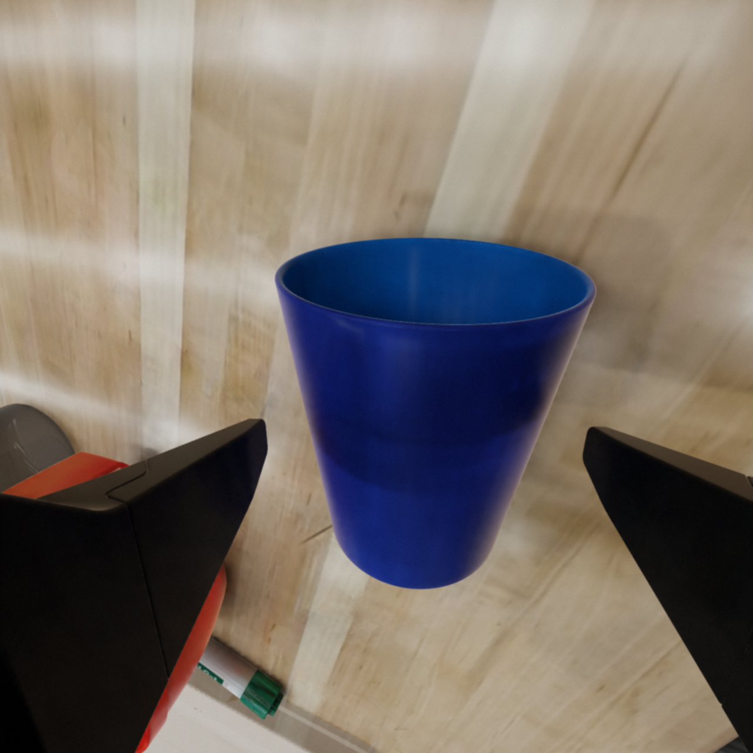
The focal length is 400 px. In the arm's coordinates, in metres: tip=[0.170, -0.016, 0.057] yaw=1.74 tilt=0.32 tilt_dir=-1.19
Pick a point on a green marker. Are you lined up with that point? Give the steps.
Green marker: pixel (237, 675)
Where the gripper would land: (456, 370)
Error right in the picture ≈ -0.137 m
Error up in the picture ≈ -0.255 m
Picture right, in the arm's axes = (cos(yaw), sin(yaw)) = (cos(1.74), sin(1.74)) = (-0.168, 0.986)
Picture up, in the arm's axes = (-sin(yaw), cos(yaw)) = (-0.986, -0.168)
Move = error right × picture right + error up × picture up = -0.137 × (-0.168, 0.986) + (-0.255) × (-0.986, -0.168) = (0.274, -0.092) m
New position = tip + move = (0.170, -0.016) + (0.274, -0.092) = (0.444, -0.108) m
Length of the move = √(0.274² + (-0.092)²) = 0.289 m
Lined up (within 0.02 m)? 0.289 ≥ 0.02, so no
